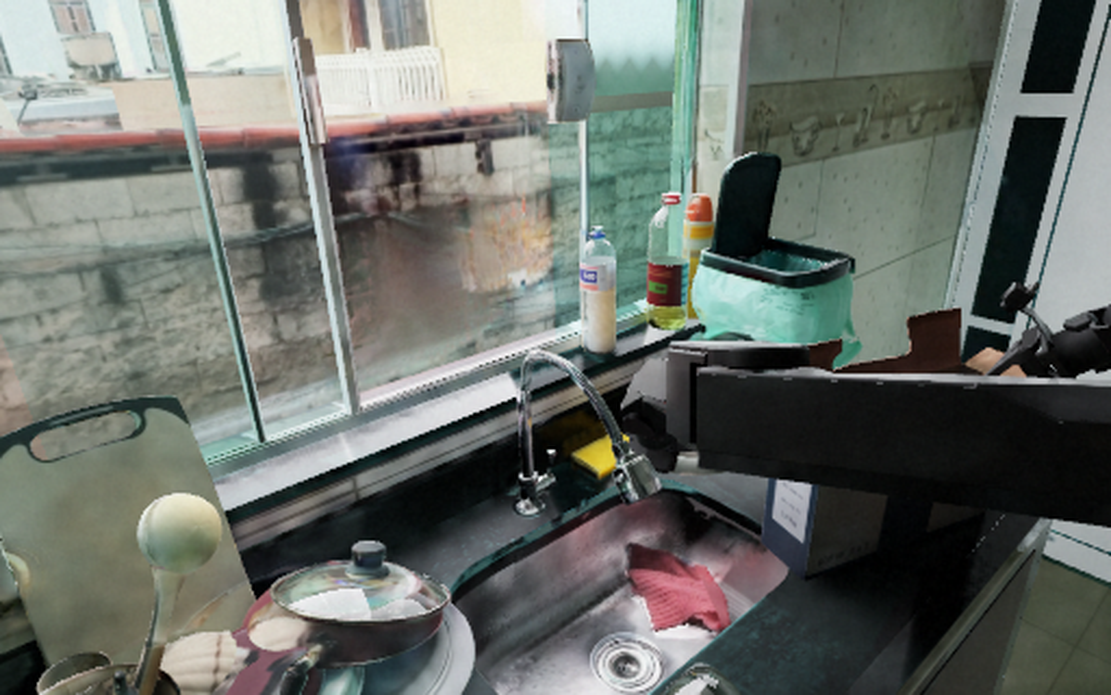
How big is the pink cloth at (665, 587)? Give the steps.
Physical size ≈ 13.5 cm
Endpoints: (631, 587), (719, 587)
Apparent size = 719 - 631 = 88 px
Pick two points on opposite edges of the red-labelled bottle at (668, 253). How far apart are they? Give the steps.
Physical size ≈ 23.2 cm
Endpoints: (668, 206), (668, 329)
Apparent size = 329 - 206 = 123 px
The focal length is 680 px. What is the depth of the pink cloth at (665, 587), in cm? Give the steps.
Depth = focal length * physical size / apparent size = 680 * 13.5 / 88 = 104.3 cm
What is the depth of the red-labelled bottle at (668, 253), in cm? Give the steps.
Depth = focal length * physical size / apparent size = 680 * 23.2 / 123 = 128.3 cm
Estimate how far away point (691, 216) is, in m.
1.290
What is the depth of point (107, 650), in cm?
71.6
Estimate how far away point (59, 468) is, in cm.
73.2
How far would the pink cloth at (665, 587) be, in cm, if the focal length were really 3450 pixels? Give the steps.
Depth = focal length * physical size / apparent size = 3450 * 13.5 / 88 = 529.3 cm
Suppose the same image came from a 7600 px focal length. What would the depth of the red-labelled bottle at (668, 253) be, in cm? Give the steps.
Depth = focal length * physical size / apparent size = 7600 * 23.2 / 123 = 1433.5 cm
